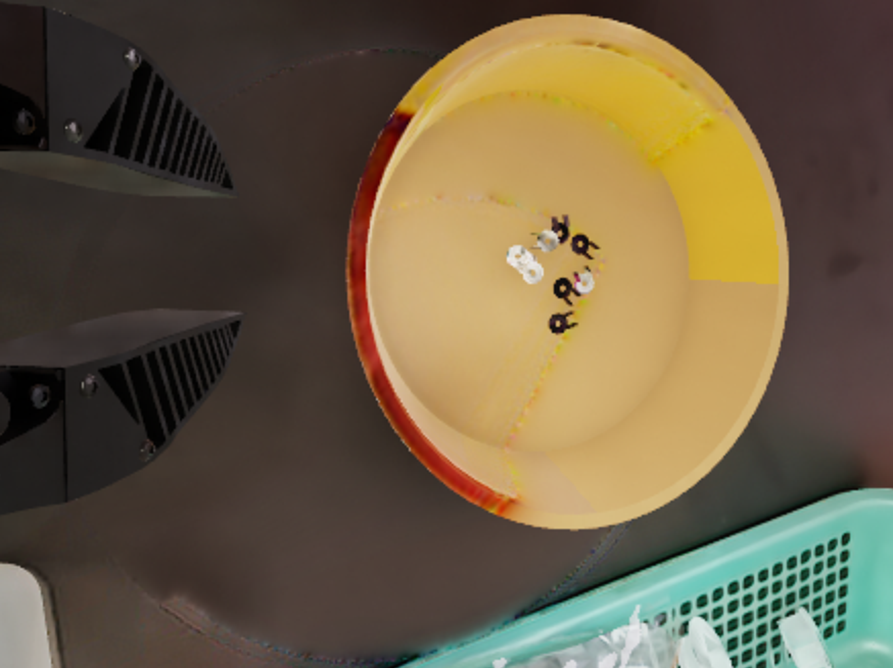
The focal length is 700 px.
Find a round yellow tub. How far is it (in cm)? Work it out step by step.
Pixel: (430, 364)
Opposite edges: (567, 14), (567, 529)
Apparent size = 529 - 14 = 515 px
True size ≈ 20.1 cm
Distance = focal length · true size / apparent size = 700 · 20.1 / 515 = 27.3 cm
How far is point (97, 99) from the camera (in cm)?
11.9
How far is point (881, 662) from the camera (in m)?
0.43
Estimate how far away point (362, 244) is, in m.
0.24
